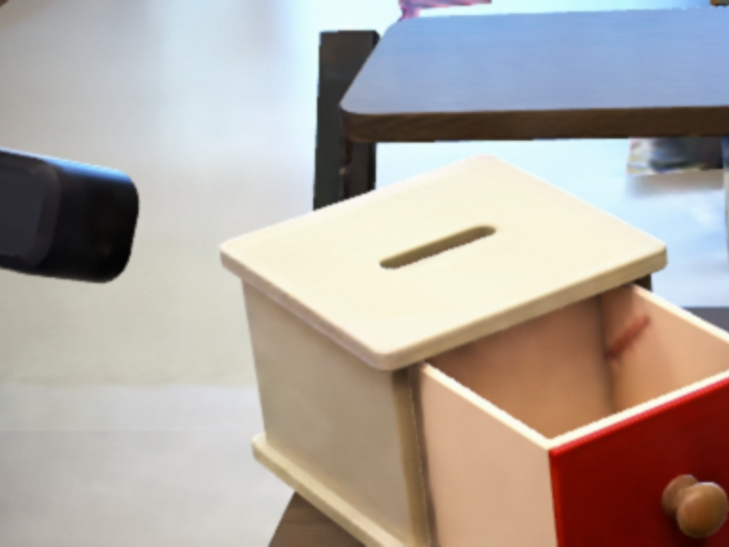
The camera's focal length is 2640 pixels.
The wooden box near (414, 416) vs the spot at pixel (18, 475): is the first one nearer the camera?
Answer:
yes
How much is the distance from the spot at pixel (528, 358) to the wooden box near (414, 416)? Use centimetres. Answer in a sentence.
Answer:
The 3D distance between the spot at pixel (528, 358) and the wooden box near (414, 416) comes to 7.0 centimetres.
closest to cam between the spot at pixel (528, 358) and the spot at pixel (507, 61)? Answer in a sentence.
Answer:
Comparing the spot at pixel (528, 358) and the spot at pixel (507, 61), the smaller distance from the camera belongs to the spot at pixel (528, 358).
